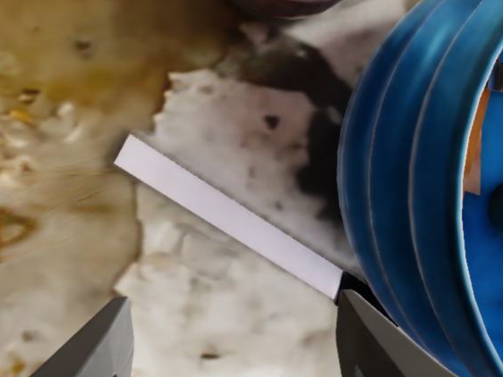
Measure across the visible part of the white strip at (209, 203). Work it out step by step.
True size ≈ 14.3 cm
Opposite edges: (121, 148), (339, 284)
Size in pixels = √((339 − 121)² + (284 − 148)²) = 257 px
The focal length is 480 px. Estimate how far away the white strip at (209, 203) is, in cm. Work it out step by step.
Distance = focal length × true size / size in pixels = 480 × 14.3 / 257 = 26.7 cm
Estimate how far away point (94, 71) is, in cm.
26.3
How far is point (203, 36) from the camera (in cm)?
26.8
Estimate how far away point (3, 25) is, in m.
0.258
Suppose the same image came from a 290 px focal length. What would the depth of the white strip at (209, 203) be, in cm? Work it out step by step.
Distance = focal length × true size / size in pixels = 290 × 14.3 / 257 = 16.1 cm
